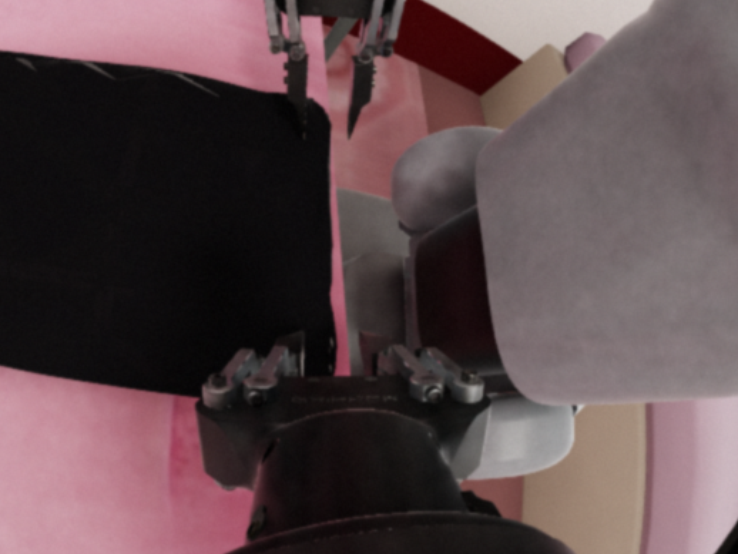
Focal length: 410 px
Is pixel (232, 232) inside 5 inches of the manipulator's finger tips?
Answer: Yep
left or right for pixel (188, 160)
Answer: Left, as far as I can tell.
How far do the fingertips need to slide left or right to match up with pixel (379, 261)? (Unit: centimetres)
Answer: From here, 7.7 centimetres right.
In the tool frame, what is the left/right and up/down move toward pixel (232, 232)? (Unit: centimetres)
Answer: It's 5.9 centimetres left and 5.9 centimetres up.
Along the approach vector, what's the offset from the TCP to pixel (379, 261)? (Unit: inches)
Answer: 12.1 inches ahead.
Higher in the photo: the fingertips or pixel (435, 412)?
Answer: The fingertips are higher in the photo.
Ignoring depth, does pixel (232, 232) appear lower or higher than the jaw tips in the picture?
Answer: Pixel (232, 232) is higher in the picture.
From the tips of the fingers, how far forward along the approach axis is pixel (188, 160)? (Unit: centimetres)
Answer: About 2.2 centimetres, forward only.
